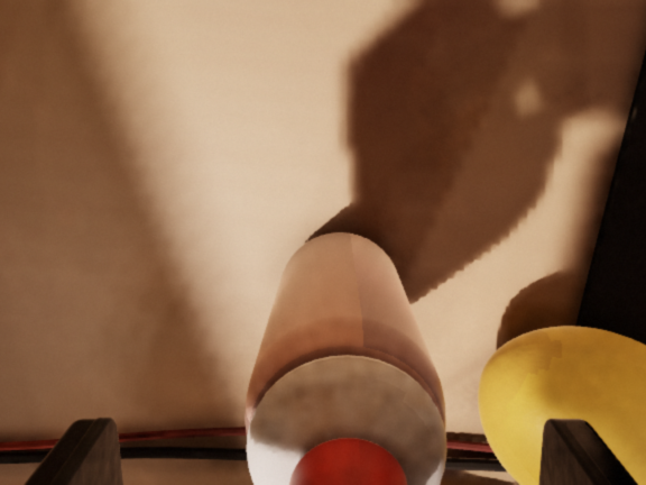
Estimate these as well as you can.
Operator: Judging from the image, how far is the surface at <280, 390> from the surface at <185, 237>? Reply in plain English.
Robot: 109 mm
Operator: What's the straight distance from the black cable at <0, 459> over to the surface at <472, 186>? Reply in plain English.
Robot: Estimated: 196 mm.
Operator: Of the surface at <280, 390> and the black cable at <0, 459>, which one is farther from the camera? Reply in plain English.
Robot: I think the black cable at <0, 459>.
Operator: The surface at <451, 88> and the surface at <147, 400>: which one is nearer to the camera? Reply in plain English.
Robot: The surface at <451, 88>, it seems.
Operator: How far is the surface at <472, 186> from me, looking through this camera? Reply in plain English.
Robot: About 192 mm.
